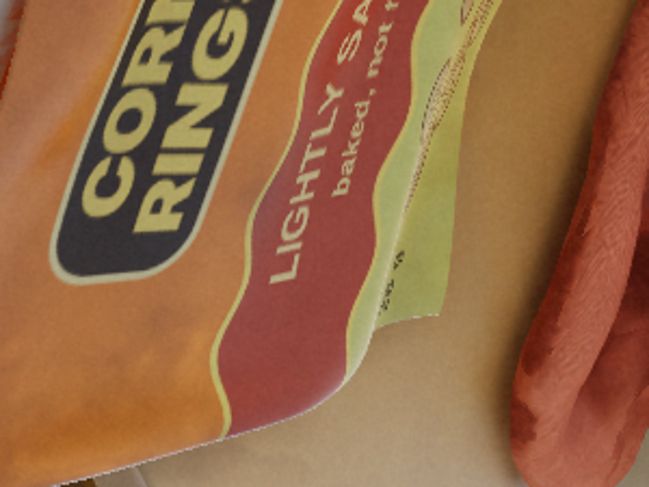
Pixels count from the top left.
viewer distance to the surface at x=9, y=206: 14 centimeters
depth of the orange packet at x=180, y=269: 17 centimeters
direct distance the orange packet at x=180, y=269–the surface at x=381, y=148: 4 centimeters
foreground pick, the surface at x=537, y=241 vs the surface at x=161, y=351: the surface at x=161, y=351
